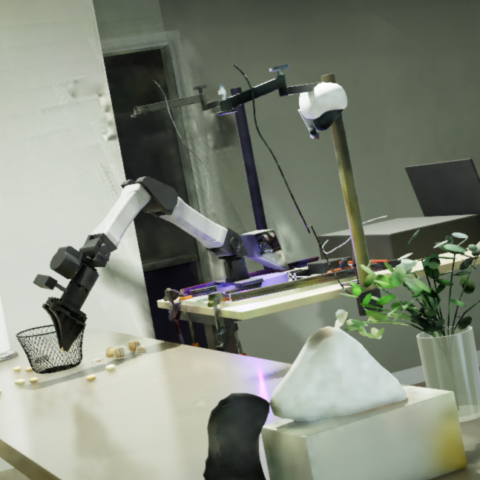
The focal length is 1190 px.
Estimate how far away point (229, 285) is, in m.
3.275
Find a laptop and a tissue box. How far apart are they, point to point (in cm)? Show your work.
Laptop: at (449, 191), depth ≈ 350.4 cm
Tissue box: at (372, 459), depth ≈ 146.9 cm
Gap across the image ≈ 69.4 cm
Depth gap = 350.4 - 146.9 = 203.5 cm
Distance = sqrt(gap across the image^2 + depth gap^2) = sqrt(69.4^2 + 203.5^2) = 215.0 cm
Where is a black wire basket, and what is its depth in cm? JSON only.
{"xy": [56, 369], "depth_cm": 307.3}
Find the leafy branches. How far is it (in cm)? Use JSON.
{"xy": [432, 303], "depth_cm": 180.6}
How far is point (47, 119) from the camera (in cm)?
449.7
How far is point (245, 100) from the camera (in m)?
2.730
